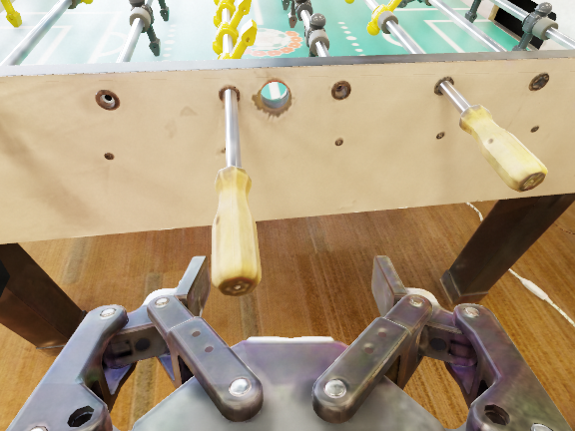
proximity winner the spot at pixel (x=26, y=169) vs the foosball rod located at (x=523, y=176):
The foosball rod located at (x=523, y=176)
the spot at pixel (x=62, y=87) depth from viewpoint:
400 millimeters
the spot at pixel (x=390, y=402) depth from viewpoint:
91 millimeters
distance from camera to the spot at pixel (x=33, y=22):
764 millimeters
